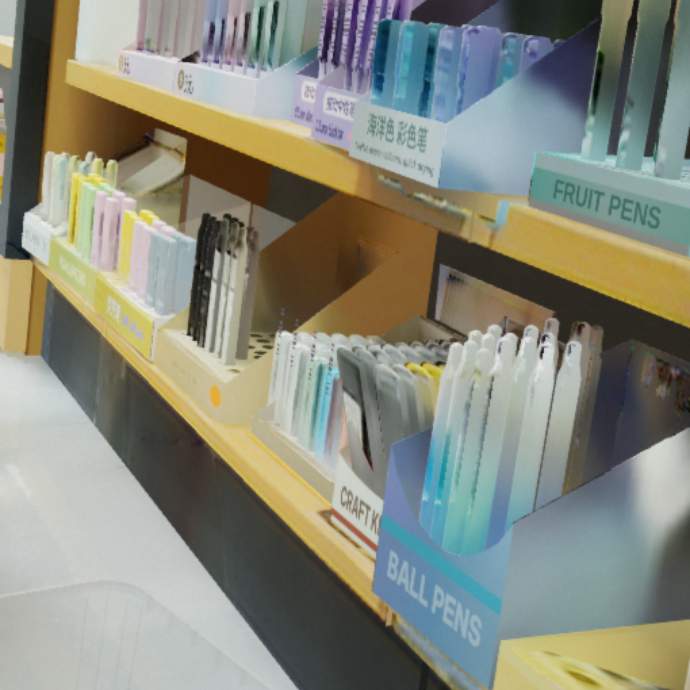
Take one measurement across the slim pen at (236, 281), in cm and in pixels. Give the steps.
Real size ≈ 9.8 cm
Edge pixels: (227, 365), (242, 227)
Apparent size = sqrt((242 - 227)^2 + (365 - 227)^2) = 139 px
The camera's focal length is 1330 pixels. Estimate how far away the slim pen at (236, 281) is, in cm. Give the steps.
Distance from the camera = focal length * real size / apparent size = 1330 * 9.8 / 139 = 93.8 cm
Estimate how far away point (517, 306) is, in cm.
84.0
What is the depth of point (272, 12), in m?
0.93
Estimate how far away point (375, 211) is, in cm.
100.6
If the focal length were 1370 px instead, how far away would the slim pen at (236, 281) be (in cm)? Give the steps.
Distance from the camera = focal length * real size / apparent size = 1370 * 9.8 / 139 = 96.6 cm
